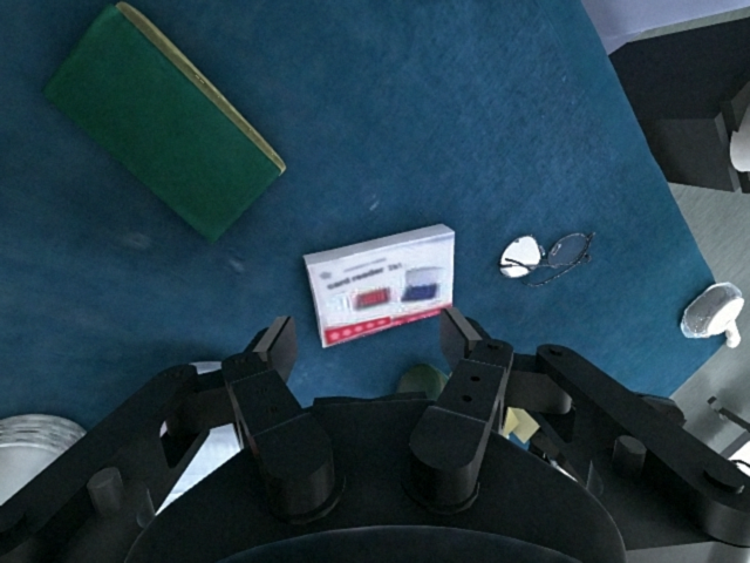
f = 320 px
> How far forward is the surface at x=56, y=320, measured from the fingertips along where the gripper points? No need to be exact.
About 8 centimeters.
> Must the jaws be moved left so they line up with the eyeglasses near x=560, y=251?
No.
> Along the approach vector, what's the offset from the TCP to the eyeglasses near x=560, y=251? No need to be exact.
About 21 centimeters.
